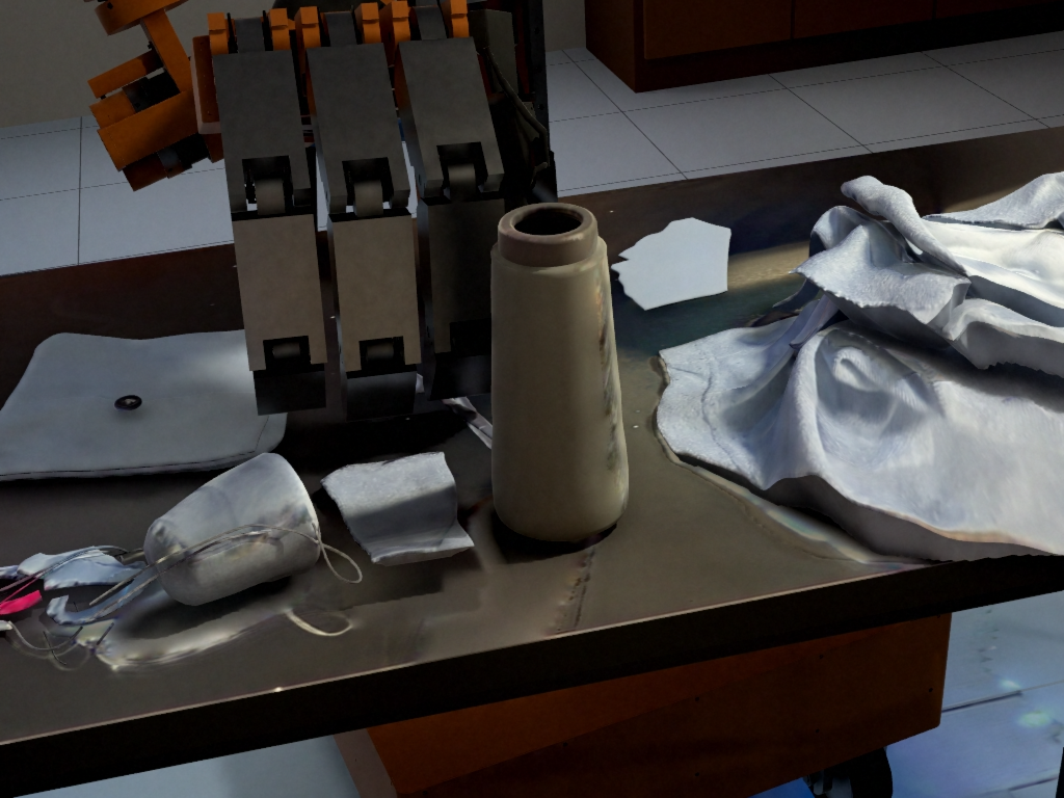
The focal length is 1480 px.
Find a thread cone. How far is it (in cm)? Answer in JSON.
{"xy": [561, 411], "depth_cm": 53.6}
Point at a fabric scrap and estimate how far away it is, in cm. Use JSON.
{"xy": [411, 504], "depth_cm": 59.0}
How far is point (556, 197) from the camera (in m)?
0.732
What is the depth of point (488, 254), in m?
0.595
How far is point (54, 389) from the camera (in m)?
0.693
